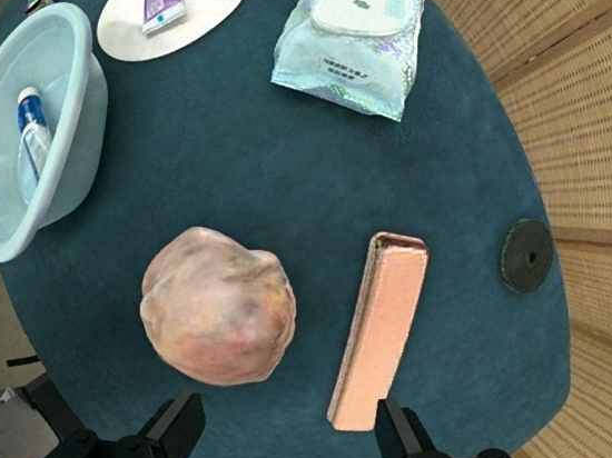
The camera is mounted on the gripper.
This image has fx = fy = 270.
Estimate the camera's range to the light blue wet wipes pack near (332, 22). Approx. 0.149 m
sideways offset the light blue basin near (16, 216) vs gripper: Left 0.337 m
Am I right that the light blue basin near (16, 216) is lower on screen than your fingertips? No
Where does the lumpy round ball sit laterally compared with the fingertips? Left 0.059 m
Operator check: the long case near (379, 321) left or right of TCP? Right
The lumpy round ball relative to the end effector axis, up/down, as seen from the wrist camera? Up 0.040 m
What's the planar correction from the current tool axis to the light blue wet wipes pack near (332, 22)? Right 0.024 m, up 0.220 m
